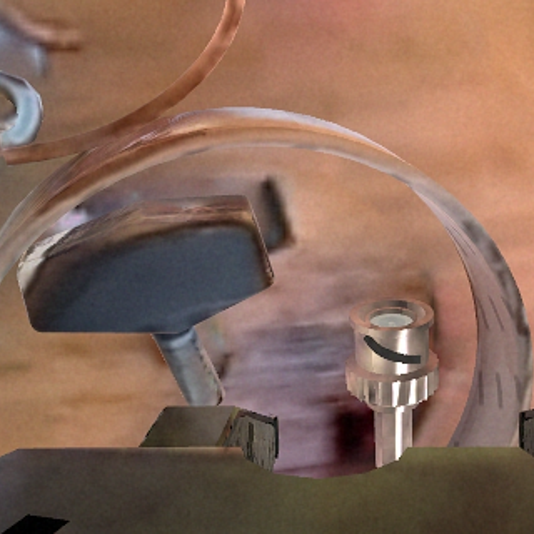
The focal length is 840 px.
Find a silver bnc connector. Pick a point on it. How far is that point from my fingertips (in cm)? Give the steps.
Where the fingertips would meet: at (387, 458), depth ≈ 11.3 cm
Silver bnc connector: at (392, 339), depth ≈ 12.6 cm
Ahead = object depth − fingertip depth = 12.6 − 11.3 = 1.3 cm
Right of the fingertips ≈ 0.1 cm
Down from the fingertips ≈ -1.5 cm
Total distance = √(ahead² + right² + down²) = √(1.3² + 0.1² + (-1.5)²) = 2.0 cm
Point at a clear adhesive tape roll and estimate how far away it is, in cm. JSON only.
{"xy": [501, 314], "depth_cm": 12.8}
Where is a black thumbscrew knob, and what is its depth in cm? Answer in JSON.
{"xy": [161, 274], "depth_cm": 11.5}
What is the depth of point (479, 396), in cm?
14.2
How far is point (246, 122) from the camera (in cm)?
10.8
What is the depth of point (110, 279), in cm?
11.4
